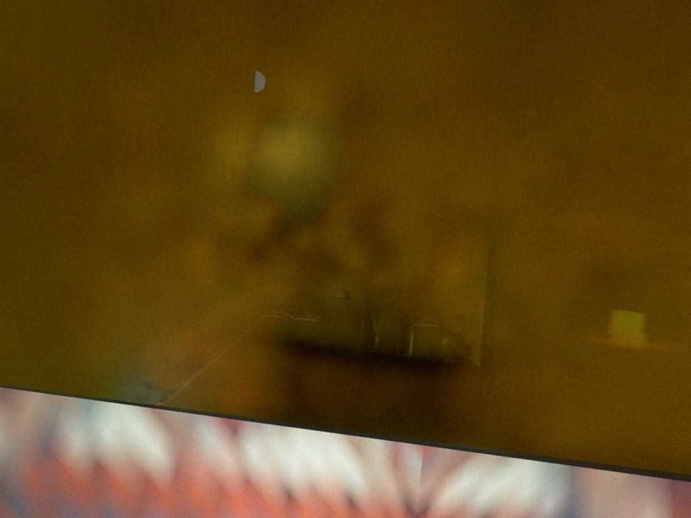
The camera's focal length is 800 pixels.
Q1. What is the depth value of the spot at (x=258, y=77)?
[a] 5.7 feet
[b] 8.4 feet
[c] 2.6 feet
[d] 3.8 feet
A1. b

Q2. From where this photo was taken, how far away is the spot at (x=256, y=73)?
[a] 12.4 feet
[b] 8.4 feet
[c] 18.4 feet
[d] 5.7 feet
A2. b

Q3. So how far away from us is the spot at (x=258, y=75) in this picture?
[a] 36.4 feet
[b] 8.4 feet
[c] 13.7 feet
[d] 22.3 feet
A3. b

